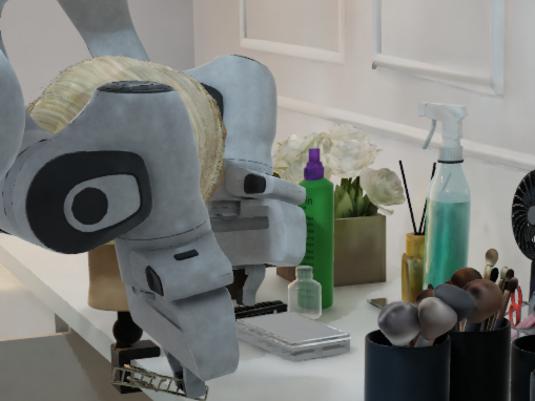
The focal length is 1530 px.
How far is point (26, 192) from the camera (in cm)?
126.9
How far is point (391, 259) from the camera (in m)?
2.48
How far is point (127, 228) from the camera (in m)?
1.31
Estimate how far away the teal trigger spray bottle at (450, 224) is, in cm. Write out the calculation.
Real size ≈ 5.5 cm
Endpoints: (425, 223), (470, 226)
Size in the image = √((470 − 425)² + (226 − 223)²) = 45 px
Depth = focal length × real size ÷ size in the image = 1530 × 5.5 ÷ 45 = 187.0 cm
